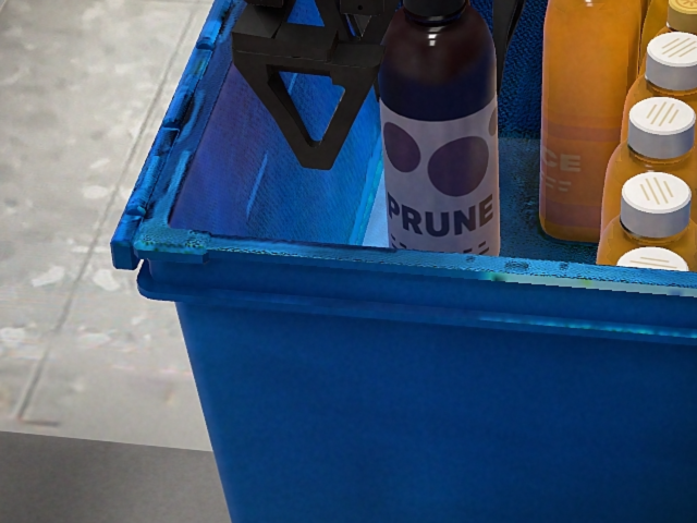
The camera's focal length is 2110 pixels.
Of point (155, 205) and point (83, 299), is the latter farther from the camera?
yes
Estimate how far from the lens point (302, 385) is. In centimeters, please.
113.9
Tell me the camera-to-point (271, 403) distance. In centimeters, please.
115.3
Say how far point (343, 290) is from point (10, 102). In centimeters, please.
153.1
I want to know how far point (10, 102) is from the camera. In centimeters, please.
253.8
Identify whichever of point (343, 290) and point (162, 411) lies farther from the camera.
point (162, 411)
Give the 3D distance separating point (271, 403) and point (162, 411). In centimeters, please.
95.2
